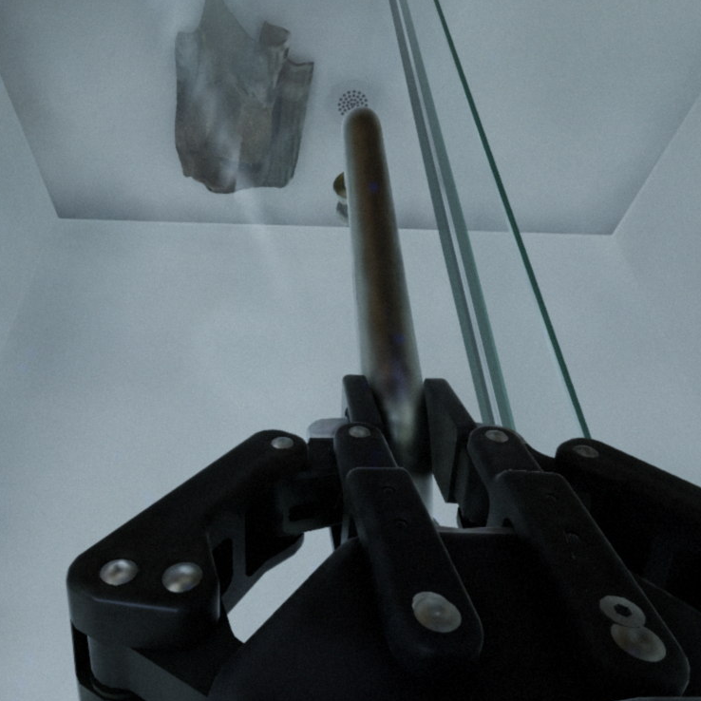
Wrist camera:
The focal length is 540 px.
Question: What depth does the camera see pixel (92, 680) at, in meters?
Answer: roughly 0.082 m

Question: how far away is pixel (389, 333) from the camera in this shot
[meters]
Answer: roughly 0.171 m

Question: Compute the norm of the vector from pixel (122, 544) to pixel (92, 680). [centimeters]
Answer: roughly 2.1 cm

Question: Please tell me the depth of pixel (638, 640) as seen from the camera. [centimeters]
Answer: roughly 7.3 cm

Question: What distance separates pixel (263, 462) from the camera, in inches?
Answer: roughly 4.4 in

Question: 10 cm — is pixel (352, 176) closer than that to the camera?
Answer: no

